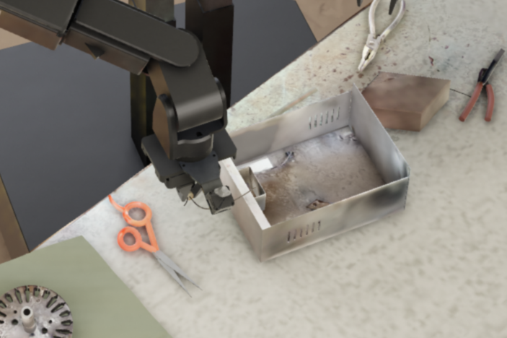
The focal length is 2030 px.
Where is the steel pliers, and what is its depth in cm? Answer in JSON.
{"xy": [371, 40], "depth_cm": 282.5}
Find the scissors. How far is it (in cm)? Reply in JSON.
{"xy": [169, 267], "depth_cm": 259.6}
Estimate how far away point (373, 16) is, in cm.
285.4
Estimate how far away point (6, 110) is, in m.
3.443
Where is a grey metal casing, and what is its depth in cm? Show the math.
Location: (361, 157)
Edge pixels: (289, 111), (338, 234)
Size in pixels = √((338 − 289)² + (234 − 111)²) = 132 px
True size ≈ 17.9 cm
Depth = focal length × true size ÷ size in pixels = 2030 × 17.9 ÷ 132 = 275.3 cm
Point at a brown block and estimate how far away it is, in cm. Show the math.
Location: (388, 99)
Edge pixels: (400, 129), (407, 74)
Size in pixels = √((407 − 400)² + (129 − 74)²) = 55 px
True size ≈ 7.7 cm
Depth = focal length × true size ÷ size in pixels = 2030 × 7.7 ÷ 55 = 284.2 cm
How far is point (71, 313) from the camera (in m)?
2.514
